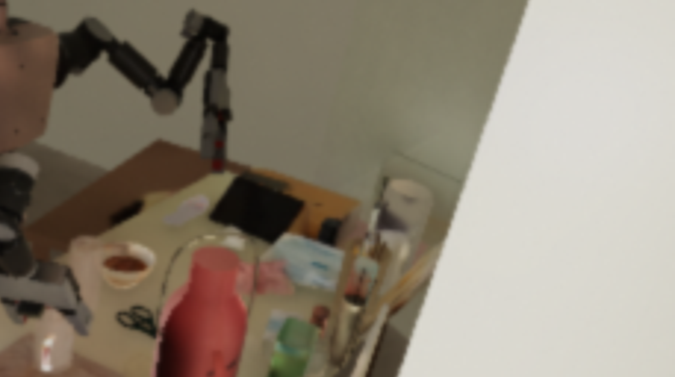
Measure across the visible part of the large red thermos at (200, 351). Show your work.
True size ≈ 14.7 cm
Edges: (156, 342), (241, 360)
Apparent size = √((241 − 156)² + (360 − 342)²) = 87 px
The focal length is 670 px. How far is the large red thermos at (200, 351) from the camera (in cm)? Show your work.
Depth = focal length × true size / apparent size = 670 × 14.7 / 87 = 113.2 cm
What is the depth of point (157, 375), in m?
1.177
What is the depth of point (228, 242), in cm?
200.4
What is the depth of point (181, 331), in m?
1.120
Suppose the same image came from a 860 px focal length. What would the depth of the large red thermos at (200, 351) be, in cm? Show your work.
Depth = focal length × true size / apparent size = 860 × 14.7 / 87 = 145.3 cm
